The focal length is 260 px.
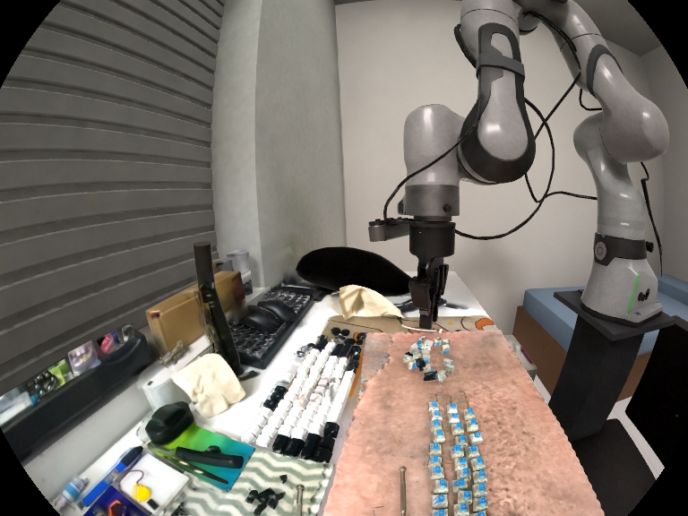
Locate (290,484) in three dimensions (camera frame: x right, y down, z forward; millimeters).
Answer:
(-55, 233, 198)

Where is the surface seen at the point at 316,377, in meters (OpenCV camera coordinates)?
(-0.044, 0.191, 0.391)

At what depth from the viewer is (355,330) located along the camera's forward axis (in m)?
0.567

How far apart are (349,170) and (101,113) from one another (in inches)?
62.03

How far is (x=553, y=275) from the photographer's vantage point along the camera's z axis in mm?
1585

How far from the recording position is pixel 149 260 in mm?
457

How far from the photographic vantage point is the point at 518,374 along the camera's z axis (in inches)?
13.26

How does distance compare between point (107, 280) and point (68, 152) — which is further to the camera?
point (107, 280)

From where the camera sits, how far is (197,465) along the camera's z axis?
0.202m

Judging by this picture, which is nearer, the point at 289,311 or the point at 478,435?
the point at 478,435

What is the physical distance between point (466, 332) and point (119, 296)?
70.7 cm

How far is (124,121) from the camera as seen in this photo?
13.73 inches

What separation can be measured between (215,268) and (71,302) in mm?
323

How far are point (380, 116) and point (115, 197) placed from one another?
1676 millimetres

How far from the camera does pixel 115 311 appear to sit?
1.216ft

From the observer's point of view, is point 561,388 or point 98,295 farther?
point 561,388

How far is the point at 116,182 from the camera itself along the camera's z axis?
0.359 m

